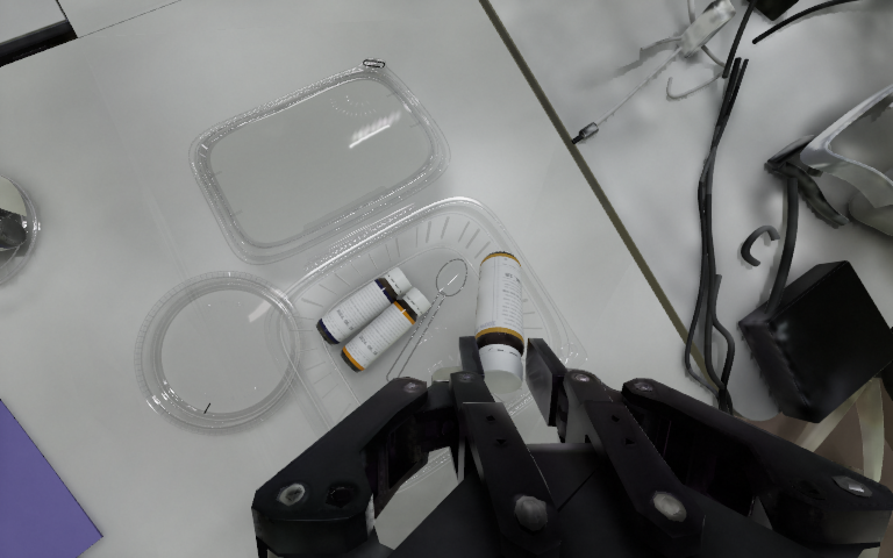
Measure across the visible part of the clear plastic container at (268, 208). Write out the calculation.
Physical size ≈ 18.4 cm
Opposite edges: (211, 212), (423, 106)
Size in the image = √((423 - 211)² + (212 - 106)²) = 237 px
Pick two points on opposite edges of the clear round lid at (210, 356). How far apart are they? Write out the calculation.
Physical size ≈ 12.3 cm
Opposite edges: (203, 274), (217, 435)
Size in the image = √((217 - 203)² + (435 - 274)²) = 162 px
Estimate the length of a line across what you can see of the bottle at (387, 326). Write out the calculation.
Physical size ≈ 6.4 cm
Opposite edges: (347, 364), (410, 306)
Size in the image = √((410 - 347)² + (364 - 306)²) = 86 px
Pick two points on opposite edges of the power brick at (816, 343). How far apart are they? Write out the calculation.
Physical size ≈ 12.1 cm
Opposite edges: (764, 376), (877, 306)
Size in the image = √((877 - 764)² + (376 - 306)²) = 133 px
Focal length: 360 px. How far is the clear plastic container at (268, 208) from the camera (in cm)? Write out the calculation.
Distance = focal length · physical size / size in the image = 360 · 18.4 / 237 = 27.9 cm
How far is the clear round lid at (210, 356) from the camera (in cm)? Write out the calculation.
Distance = focal length · physical size / size in the image = 360 · 12.3 / 162 = 27.3 cm
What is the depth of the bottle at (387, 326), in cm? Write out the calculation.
Distance = focal length · physical size / size in the image = 360 · 6.4 / 86 = 26.8 cm
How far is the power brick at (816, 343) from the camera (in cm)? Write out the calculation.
Distance = focal length · physical size / size in the image = 360 · 12.1 / 133 = 32.8 cm
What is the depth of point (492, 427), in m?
0.089
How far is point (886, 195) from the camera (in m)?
0.331
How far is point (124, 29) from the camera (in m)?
0.309
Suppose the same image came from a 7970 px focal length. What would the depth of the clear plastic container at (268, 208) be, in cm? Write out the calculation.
Distance = focal length · physical size / size in the image = 7970 · 18.4 / 237 = 618.8 cm
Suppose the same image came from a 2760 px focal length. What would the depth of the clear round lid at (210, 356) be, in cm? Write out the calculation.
Distance = focal length · physical size / size in the image = 2760 · 12.3 / 162 = 209.6 cm
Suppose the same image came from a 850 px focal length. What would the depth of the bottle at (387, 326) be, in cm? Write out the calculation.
Distance = focal length · physical size / size in the image = 850 · 6.4 / 86 = 63.3 cm
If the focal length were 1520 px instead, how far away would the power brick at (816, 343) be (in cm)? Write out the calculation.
Distance = focal length · physical size / size in the image = 1520 · 12.1 / 133 = 138.3 cm
